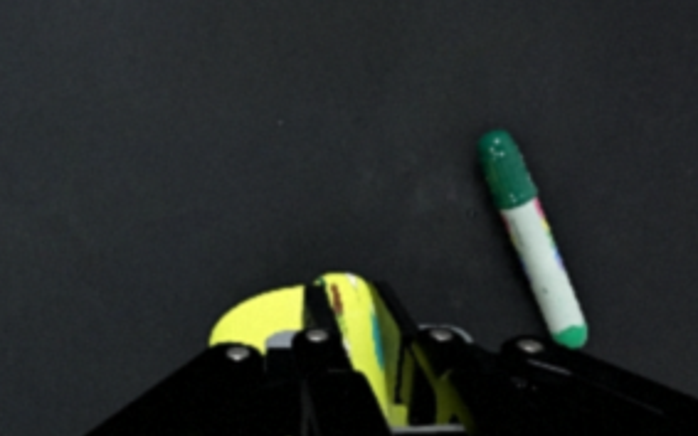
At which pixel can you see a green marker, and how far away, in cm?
(568, 323), 28.9 cm

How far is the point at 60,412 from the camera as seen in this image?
24.9cm

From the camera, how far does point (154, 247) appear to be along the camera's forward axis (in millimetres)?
245

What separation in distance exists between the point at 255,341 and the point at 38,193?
0.12 metres

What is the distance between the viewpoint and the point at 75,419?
0.25 m

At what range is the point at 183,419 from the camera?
0.310ft

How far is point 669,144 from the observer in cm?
29.9

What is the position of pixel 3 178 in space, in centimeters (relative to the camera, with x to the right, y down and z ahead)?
(-15.1, -1.6, 22.1)

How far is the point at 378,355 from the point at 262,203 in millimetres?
120

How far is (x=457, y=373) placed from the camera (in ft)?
0.35

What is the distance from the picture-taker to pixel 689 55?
29.1cm

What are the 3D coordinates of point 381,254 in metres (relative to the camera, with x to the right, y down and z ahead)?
(0.012, 0.020, 0.274)

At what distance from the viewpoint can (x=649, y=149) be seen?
0.30 metres
